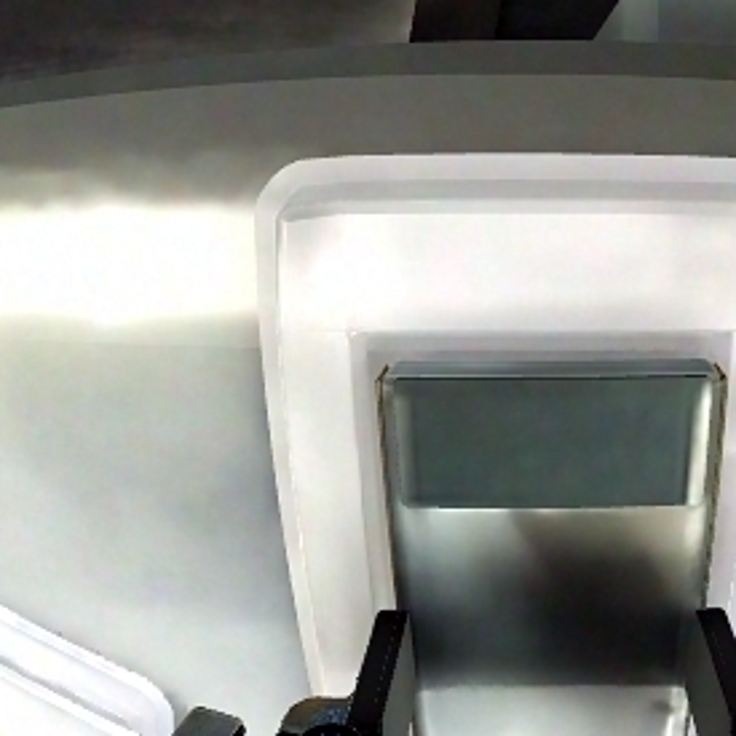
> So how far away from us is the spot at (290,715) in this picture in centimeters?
about 12.7 centimetres
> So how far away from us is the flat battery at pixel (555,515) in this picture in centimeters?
about 13.8 centimetres
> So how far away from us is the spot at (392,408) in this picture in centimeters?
about 13.8 centimetres
